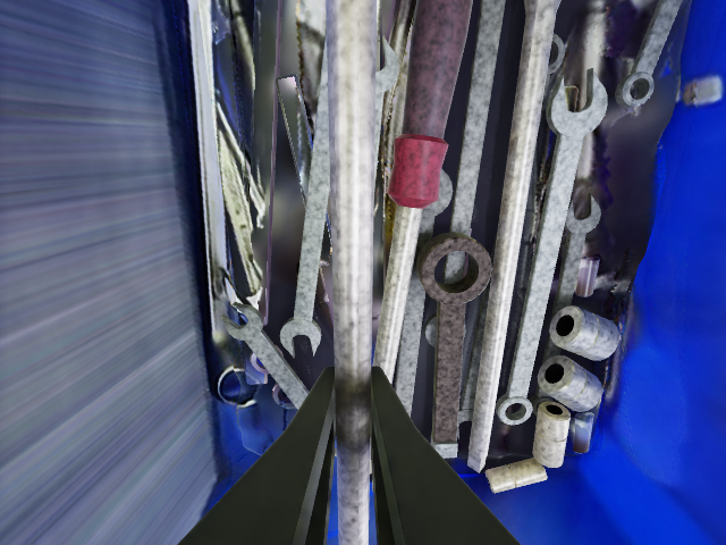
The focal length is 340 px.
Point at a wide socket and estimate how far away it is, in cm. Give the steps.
Pixel: (588, 387)
Edge pixels: (559, 400), (581, 366)
Span in the image = √((581 - 559)² + (400 - 366)²) = 40 px
Real span ≈ 2.3 cm
Distance = focal length × real span / span in the image = 340 × 2.3 / 40 = 19.5 cm
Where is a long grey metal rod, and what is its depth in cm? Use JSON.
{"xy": [347, 110], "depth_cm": 7.0}
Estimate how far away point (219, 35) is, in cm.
15.7
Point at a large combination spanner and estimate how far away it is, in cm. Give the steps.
Pixel: (546, 263)
Edge pixels: (499, 418), (575, 112)
Span in the image = √((575 - 499)² + (418 - 112)²) = 315 px
Real span ≈ 17.8 cm
Distance = focal length × real span / span in the image = 340 × 17.8 / 315 = 19.2 cm
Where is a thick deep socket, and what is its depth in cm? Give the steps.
Pixel: (548, 439)
Edge pixels: (546, 466), (555, 402)
Span in the image = √((555 - 546)² + (466 - 402)²) = 65 px
Real span ≈ 4.1 cm
Distance = focal length × real span / span in the image = 340 × 4.1 / 65 = 21.4 cm
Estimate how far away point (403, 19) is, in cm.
15.8
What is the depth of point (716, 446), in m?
0.164
